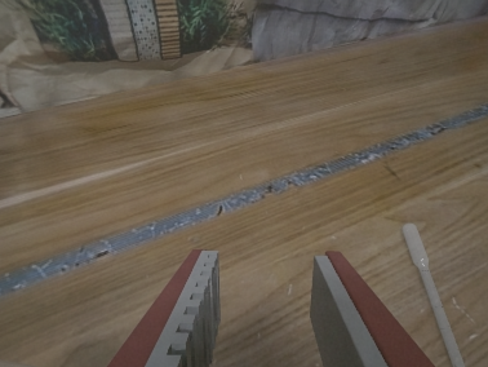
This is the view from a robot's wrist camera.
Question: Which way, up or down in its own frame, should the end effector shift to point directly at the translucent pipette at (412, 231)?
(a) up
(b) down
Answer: (b) down

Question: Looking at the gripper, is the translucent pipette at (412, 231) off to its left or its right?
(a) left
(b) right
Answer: (b) right

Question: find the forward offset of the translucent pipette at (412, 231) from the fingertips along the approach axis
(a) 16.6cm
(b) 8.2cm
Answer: (a) 16.6cm

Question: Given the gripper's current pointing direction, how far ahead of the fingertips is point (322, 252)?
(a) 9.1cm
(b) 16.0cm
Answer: (b) 16.0cm

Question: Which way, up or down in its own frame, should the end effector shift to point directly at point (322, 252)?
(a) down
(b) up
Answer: (a) down

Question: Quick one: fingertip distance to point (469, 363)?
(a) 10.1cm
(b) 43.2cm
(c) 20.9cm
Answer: (c) 20.9cm

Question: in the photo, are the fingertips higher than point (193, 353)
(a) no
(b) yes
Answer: (b) yes

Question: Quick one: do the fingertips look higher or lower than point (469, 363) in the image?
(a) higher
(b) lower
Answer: (a) higher

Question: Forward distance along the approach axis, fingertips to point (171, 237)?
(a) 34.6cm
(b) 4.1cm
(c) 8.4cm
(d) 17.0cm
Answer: (d) 17.0cm

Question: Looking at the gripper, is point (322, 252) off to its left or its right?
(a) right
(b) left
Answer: (a) right

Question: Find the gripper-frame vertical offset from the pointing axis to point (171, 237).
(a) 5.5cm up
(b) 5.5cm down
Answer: (b) 5.5cm down

